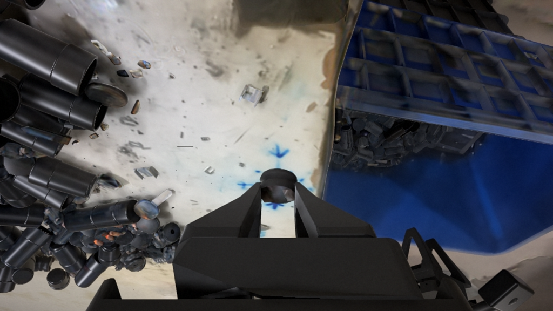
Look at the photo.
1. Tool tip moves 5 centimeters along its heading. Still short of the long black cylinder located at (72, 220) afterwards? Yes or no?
Yes.
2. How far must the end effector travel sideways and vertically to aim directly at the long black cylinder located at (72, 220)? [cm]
Left by 19.7 centimeters, down by 10.0 centimeters.
